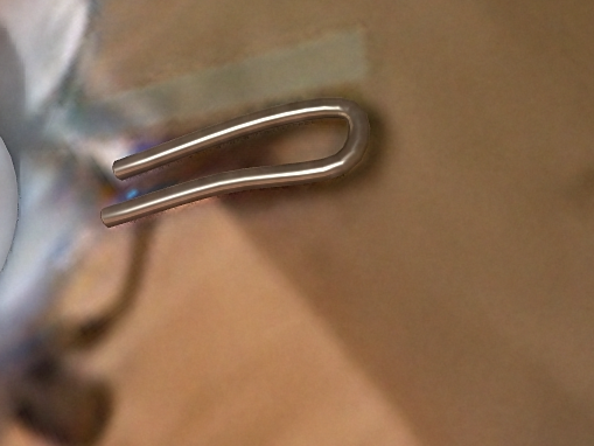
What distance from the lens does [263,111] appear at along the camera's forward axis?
7.47 inches

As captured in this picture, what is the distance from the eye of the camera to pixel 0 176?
19.1cm

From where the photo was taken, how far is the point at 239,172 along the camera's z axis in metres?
0.19

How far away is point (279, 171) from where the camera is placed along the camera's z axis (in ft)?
0.60
